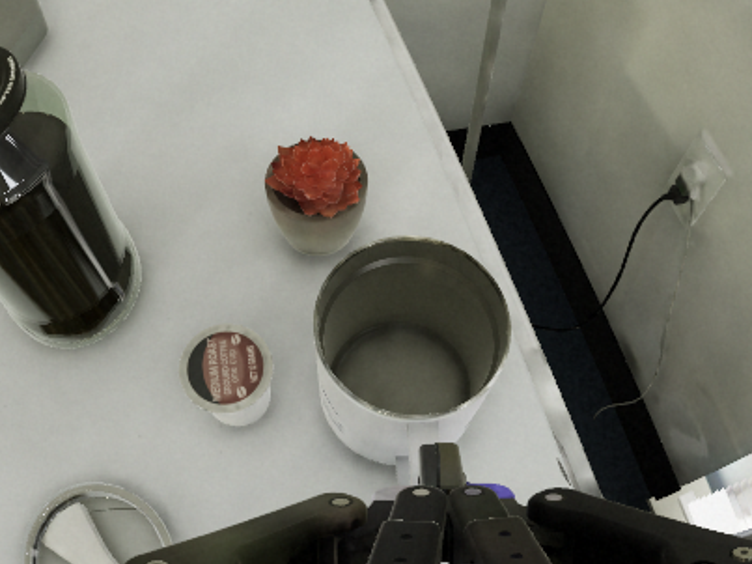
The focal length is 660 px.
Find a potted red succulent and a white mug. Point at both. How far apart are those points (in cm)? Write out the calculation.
Potted red succulent: at (310, 183), depth ≈ 36.1 cm
White mug: at (376, 312), depth ≈ 36.7 cm
Gap in the image plane ≈ 8.0 cm
Depth gap = 36.7 - 36.1 = 0.6 cm
Straight-line distance = √(gap in the image plane² + depth gap²) = √(8.0² + 0.6²) = 8.0 cm
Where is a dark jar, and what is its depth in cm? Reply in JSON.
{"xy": [45, 204], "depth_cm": 26.7}
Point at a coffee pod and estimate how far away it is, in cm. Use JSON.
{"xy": [230, 376], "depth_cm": 31.8}
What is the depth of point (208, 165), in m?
0.45
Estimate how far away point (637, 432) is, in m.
1.01
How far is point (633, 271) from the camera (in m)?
0.95
